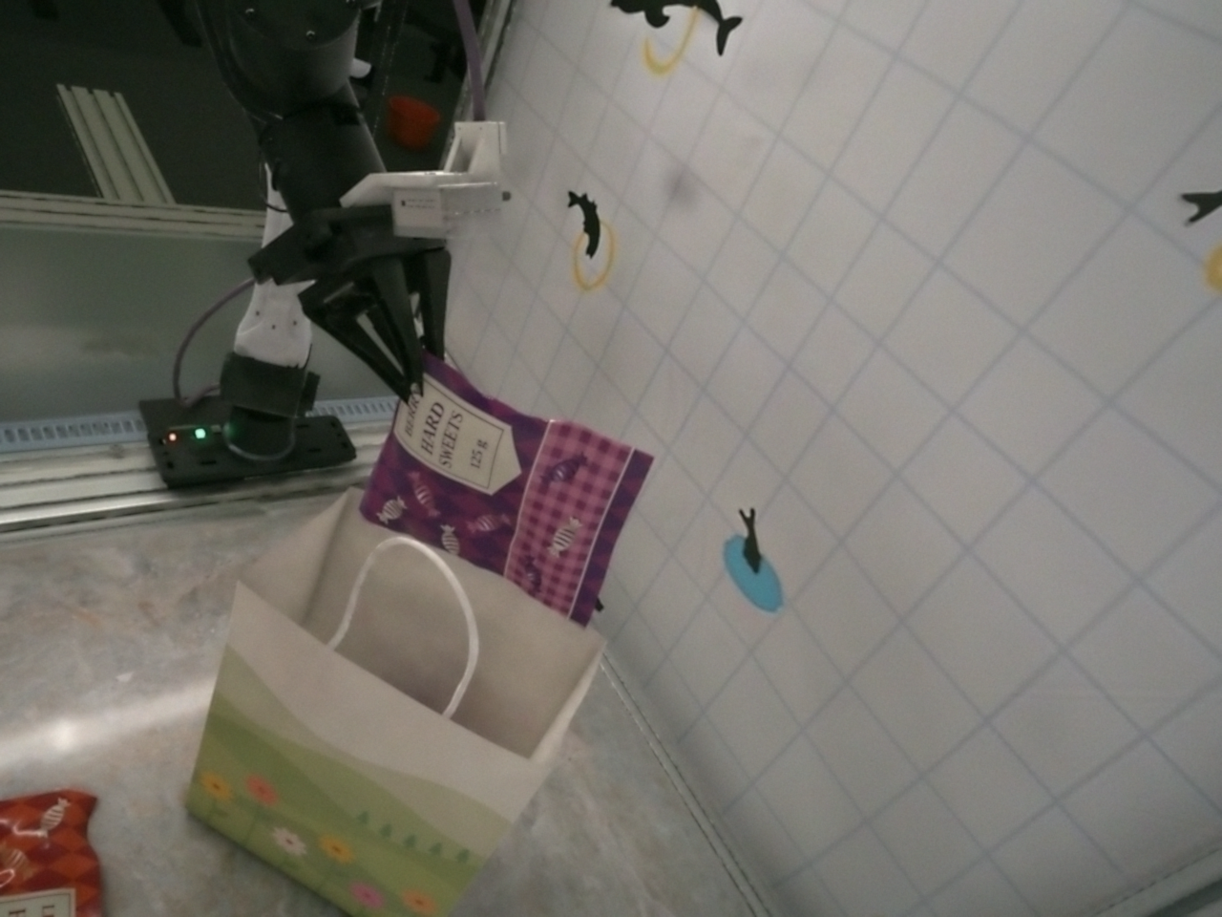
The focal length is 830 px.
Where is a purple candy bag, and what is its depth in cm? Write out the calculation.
Position in the image: (573, 476)
Endpoints: (391, 427), (617, 538)
Span in the image = sqrt((617 - 391)**2 + (538 - 427)**2) = 252 px
Real span ~ 14.4 cm
Depth = focal length * real span / span in the image = 830 * 14.4 / 252 = 47.4 cm
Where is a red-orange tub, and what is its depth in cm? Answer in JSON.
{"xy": [415, 125], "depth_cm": 160.9}
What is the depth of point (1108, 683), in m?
0.563
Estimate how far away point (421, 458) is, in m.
0.467
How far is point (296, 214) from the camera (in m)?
0.433
